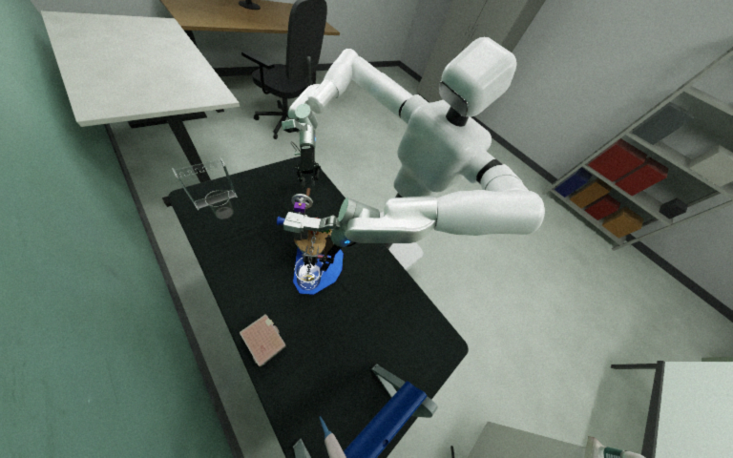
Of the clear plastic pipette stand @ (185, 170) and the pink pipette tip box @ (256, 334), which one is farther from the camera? clear plastic pipette stand
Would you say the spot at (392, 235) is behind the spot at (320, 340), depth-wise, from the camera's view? No
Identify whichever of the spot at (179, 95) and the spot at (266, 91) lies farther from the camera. spot at (266, 91)
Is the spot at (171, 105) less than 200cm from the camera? Yes
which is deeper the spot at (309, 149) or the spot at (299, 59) spot at (299, 59)
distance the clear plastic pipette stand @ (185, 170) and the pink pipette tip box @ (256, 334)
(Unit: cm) 60.5
